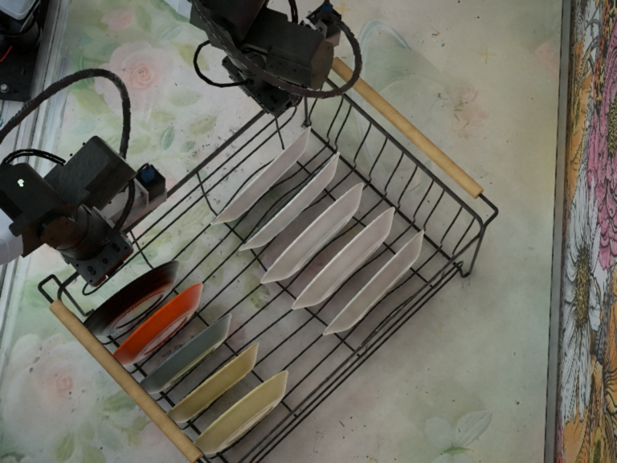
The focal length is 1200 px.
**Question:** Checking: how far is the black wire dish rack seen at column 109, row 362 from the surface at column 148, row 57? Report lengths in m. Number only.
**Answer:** 0.5

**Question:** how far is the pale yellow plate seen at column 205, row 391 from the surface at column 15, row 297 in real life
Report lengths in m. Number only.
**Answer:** 0.3

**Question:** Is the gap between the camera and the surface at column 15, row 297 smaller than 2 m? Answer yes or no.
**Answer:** Yes

